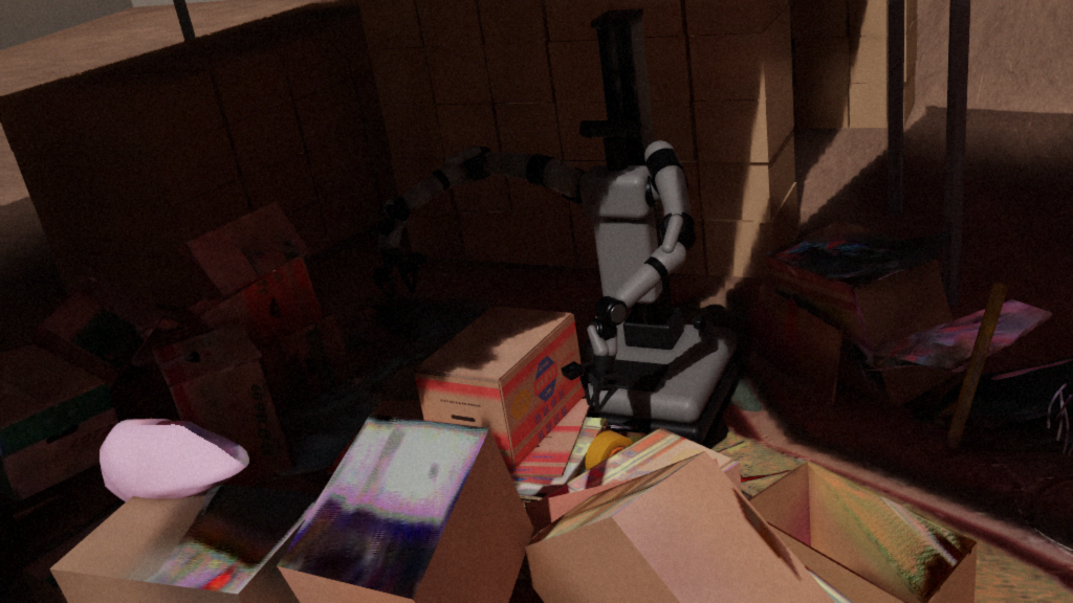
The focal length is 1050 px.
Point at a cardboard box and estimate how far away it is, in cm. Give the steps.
Position in the image: (224, 260)
Endpoints: (196, 273), (292, 226)
Apparent size = sqrt((292 - 196)^2 + (273 - 226)^2) = 107 px
True size ≈ 37.4 cm
Depth = focal length * true size / apparent size = 1050 * 37.4 / 107 = 367.0 cm
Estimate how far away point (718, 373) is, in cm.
316.1
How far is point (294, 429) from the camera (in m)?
3.521
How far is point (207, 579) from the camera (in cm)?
169.9
